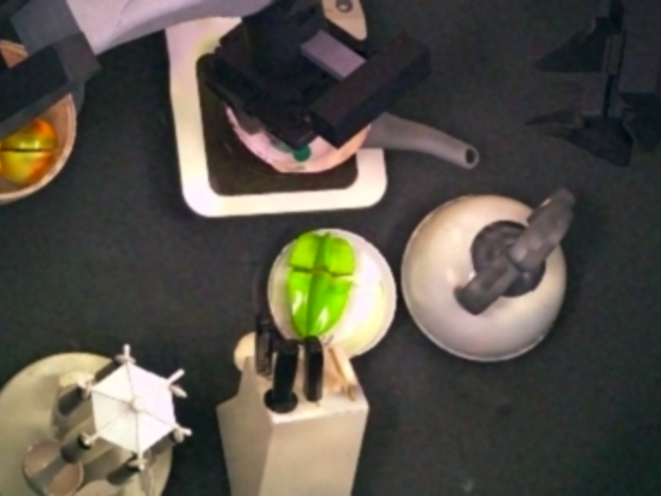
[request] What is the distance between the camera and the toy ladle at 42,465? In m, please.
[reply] around 2.20 m
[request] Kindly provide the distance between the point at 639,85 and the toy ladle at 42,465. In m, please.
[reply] around 0.50 m
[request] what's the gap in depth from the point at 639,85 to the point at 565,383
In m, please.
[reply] around 0.32 m
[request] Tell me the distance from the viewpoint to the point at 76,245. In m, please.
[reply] around 2.28 m
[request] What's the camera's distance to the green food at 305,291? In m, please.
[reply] around 2.29 m
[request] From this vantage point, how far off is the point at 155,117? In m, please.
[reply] around 2.32 m
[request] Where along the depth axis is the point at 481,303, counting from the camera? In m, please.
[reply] around 2.25 m
